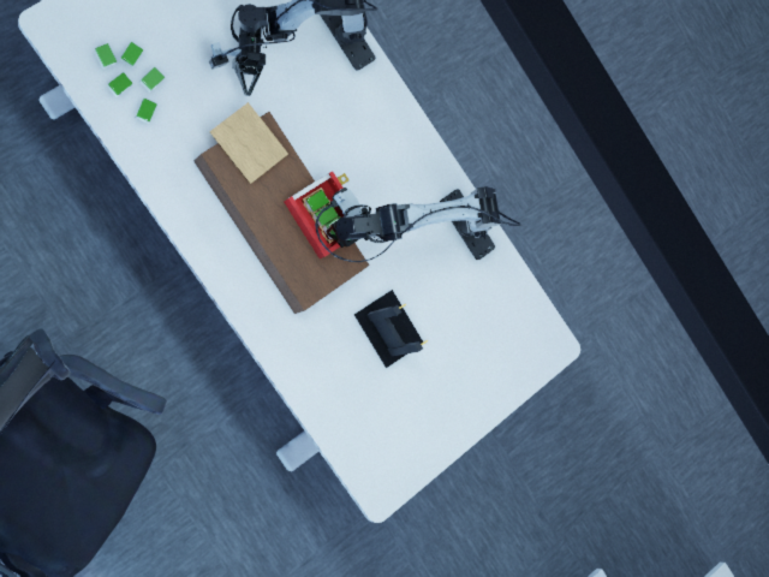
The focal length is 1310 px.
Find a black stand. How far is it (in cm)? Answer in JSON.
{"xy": [388, 334], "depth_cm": 348.0}
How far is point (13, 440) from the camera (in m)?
3.394
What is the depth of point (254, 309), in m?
3.422
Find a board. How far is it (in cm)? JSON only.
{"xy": [237, 132], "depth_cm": 335.6}
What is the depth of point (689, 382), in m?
4.746
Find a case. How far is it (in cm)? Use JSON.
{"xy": [269, 231], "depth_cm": 336.5}
